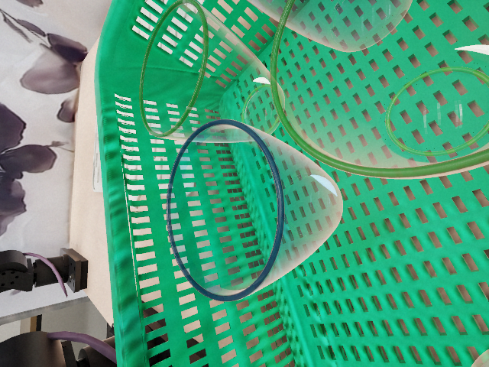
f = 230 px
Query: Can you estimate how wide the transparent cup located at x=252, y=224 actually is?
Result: 0.076m.
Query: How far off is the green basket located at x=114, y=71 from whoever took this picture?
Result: 0.180m.
